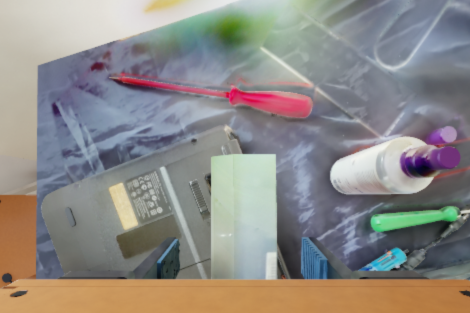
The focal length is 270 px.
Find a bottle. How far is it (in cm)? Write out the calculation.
Location: (381, 169)
Endpoints: (382, 144), (382, 194)
Size in pixels = 194 - 144 = 50 px
Physical size: about 4.5 cm
Depth = focal length * physical size / size in pixels = 270 * 4.5 / 50 = 24.3 cm
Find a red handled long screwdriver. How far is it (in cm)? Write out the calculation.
Location: (288, 107)
Endpoints: (115, 79), (311, 107)
Size in pixels = sqrt((311 - 115)^2 + (107 - 79)^2) = 198 px
Physical size: about 25.2 cm
Depth = focal length * physical size / size in pixels = 270 * 25.2 / 198 = 34.4 cm
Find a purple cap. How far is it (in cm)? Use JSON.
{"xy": [445, 136], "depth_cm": 33.2}
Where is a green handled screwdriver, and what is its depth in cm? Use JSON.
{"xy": [454, 214], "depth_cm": 33.1}
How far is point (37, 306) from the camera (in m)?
0.08
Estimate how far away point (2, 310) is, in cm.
7.4
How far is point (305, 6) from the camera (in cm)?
35.6
